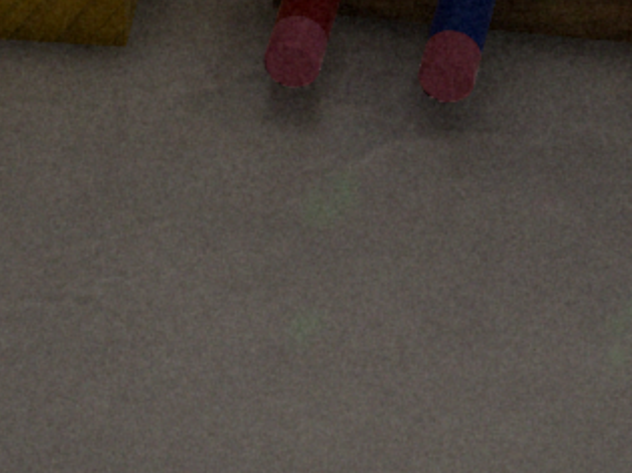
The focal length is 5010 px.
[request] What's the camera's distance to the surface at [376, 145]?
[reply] 29.2 inches.
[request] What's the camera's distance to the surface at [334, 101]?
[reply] 29.5 inches.
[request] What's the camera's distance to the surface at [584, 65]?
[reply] 29.8 inches.
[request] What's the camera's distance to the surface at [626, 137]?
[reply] 29.2 inches.
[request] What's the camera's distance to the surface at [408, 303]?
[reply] 28.0 inches.
